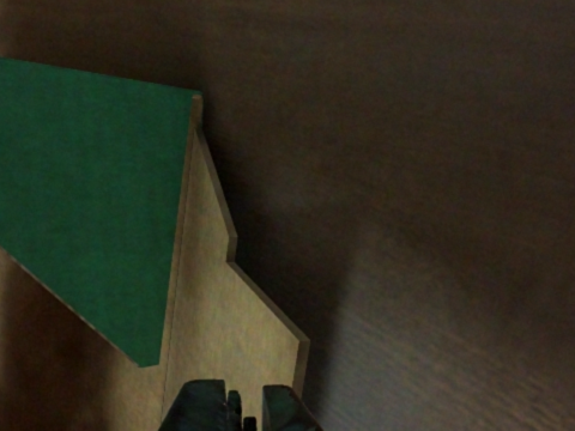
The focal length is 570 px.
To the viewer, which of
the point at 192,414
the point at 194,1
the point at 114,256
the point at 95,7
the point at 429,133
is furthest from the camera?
the point at 95,7

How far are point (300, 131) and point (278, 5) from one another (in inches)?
1.45

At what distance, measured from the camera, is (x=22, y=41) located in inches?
12.36

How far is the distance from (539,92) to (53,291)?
0.119 meters

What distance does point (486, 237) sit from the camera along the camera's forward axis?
11.6cm

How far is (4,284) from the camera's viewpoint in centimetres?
33.6

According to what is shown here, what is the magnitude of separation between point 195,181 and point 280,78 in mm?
44

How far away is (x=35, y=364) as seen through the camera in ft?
0.983

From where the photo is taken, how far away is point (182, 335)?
0.186 meters

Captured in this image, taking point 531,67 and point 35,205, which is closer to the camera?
point 531,67

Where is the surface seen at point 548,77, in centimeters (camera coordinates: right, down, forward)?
(4.8, -2.6, 10.7)

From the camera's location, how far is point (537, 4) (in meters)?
0.108

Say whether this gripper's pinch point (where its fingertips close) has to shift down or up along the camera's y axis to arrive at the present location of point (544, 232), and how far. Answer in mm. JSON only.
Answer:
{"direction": "up", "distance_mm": 32}

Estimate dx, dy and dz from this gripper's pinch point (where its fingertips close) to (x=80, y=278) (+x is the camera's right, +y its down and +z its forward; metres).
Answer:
(-0.047, -0.018, 0.054)

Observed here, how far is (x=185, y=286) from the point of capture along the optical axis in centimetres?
18.6

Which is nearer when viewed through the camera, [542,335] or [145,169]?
[542,335]

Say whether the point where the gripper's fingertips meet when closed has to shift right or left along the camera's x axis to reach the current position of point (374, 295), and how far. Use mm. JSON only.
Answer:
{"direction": "right", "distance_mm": 28}

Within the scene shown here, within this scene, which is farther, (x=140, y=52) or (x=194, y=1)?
(x=140, y=52)

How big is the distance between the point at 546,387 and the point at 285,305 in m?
0.072

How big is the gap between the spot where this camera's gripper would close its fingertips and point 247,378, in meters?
0.041

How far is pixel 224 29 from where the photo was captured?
0.178 meters

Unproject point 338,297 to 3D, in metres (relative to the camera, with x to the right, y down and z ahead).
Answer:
(0.013, 0.021, 0.146)

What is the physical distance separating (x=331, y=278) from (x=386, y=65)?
54 millimetres

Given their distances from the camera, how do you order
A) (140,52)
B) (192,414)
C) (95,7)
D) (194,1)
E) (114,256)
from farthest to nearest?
(95,7) → (140,52) → (194,1) → (114,256) → (192,414)

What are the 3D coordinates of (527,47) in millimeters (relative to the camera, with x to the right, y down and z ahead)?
(45, -32, 110)

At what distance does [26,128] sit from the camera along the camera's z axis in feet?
0.470

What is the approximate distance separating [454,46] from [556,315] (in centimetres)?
5.8
